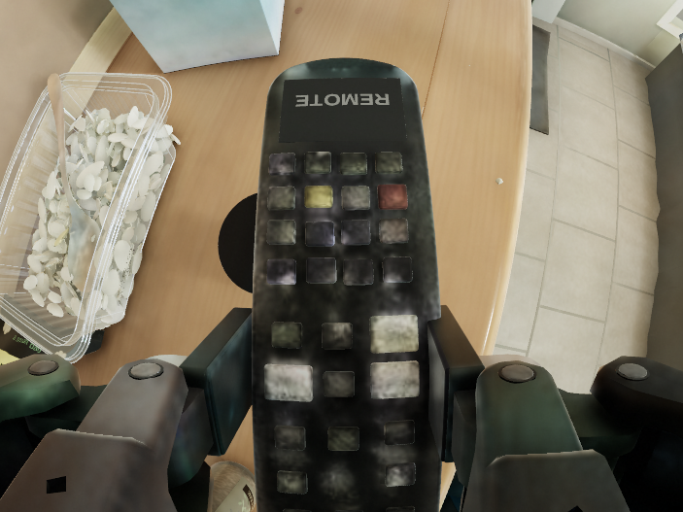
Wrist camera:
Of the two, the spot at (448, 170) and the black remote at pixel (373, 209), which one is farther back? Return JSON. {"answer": "spot at (448, 170)"}
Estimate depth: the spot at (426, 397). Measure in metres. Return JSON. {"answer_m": 0.074}
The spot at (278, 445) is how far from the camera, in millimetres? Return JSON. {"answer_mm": 72}
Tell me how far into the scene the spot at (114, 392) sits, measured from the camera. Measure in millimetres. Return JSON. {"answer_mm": 41}
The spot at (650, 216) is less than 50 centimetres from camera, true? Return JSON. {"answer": false}
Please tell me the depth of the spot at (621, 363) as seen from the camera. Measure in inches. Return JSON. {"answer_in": 1.7}
